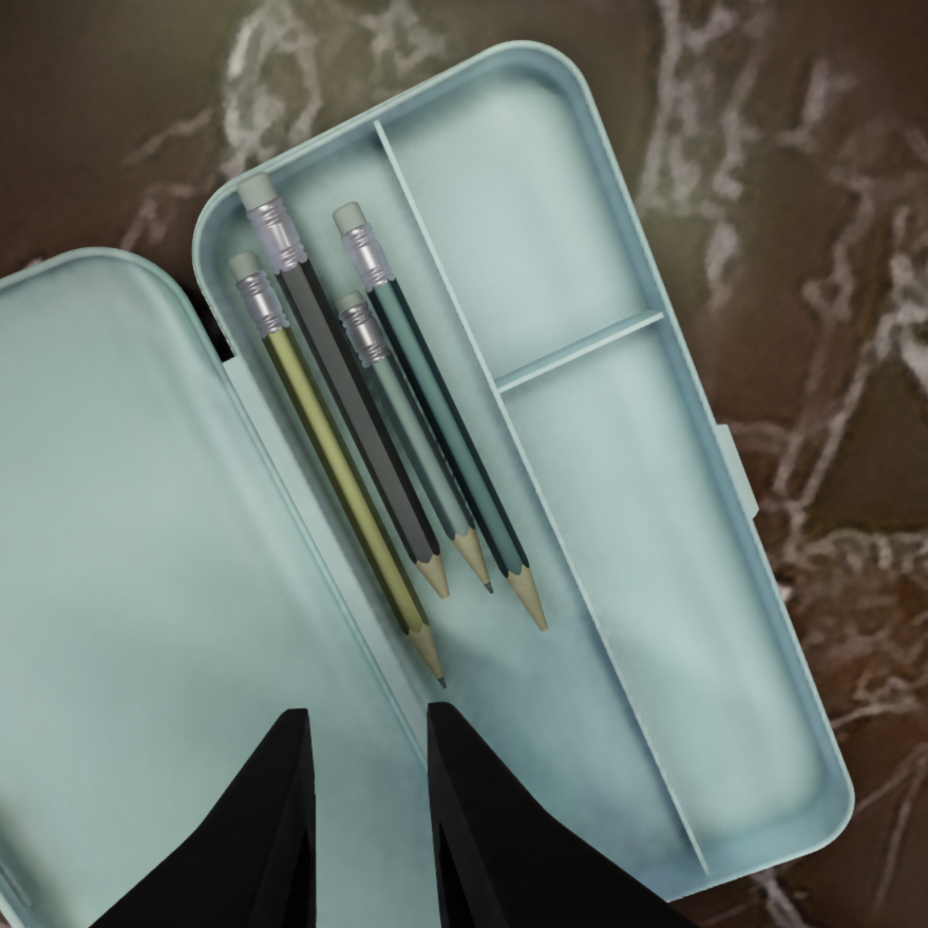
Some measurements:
From the fingertips, how far forward (along the gripper axis) is the black pencil at (413, 535)? -> 9.5 centimetres
What's the left/right, up/down, in/out move that gets the jaws onto the teal pencil at (392, 390)? -> right 0.8 centimetres, up 1.1 centimetres, forward 10.5 centimetres
What advance is still needed to bring the fingertips level with the yellow writing utensil at (346, 483)? -> 10.1 centimetres
In the eye-in-hand camera, how far vertically is the green pencil at (431, 390) from the gripper's approach line? -> up 1.1 centimetres
